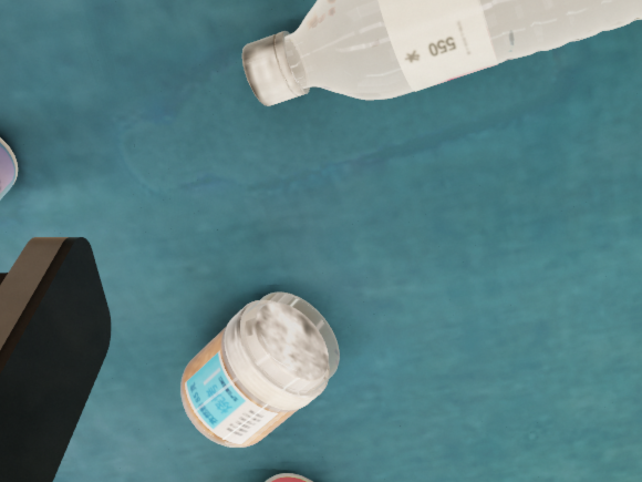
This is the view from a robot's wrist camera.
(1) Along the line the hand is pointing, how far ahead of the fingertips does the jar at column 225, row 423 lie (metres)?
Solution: 0.212
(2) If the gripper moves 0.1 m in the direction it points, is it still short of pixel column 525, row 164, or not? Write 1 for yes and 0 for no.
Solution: 1
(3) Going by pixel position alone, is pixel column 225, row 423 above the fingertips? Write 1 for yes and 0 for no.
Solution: 0
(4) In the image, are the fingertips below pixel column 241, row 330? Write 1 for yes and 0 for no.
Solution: 0
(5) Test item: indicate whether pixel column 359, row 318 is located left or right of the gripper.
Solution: left
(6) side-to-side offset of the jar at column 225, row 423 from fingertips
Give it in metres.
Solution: left by 0.100
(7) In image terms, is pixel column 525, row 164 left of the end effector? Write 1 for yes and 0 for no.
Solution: 0
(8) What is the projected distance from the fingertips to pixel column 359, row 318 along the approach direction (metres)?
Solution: 0.283
